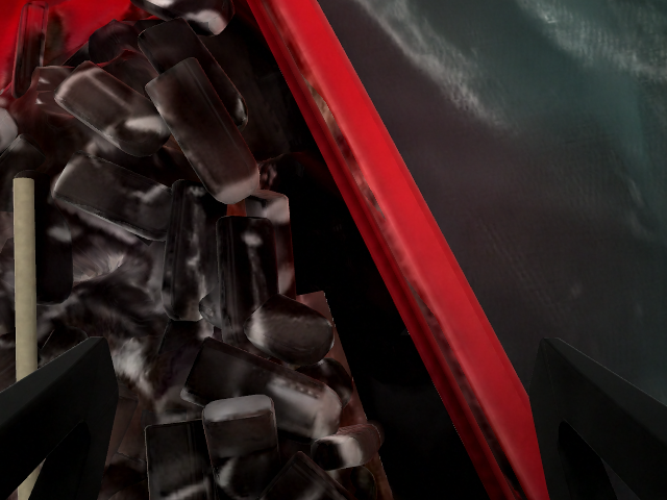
**The thin wooden stick seen at [26, 294] is how far from the camera?
a: 403 mm
b: 193 mm
c: 843 mm
d: 92 mm**
b

**What distance is the dark rounded rectangular block seen at [207, 135] from the camera at?
a: 193 mm
b: 112 mm**
a

**Tell me the distance from the viewpoint to the red plastic tray seen at [392, 222].
a: 42 mm
b: 85 mm
c: 170 mm**
c

**In this picture, how far from the camera is the point at [587, 476]?
a: 457 mm
b: 101 mm
c: 48 mm
d: 215 mm**
b

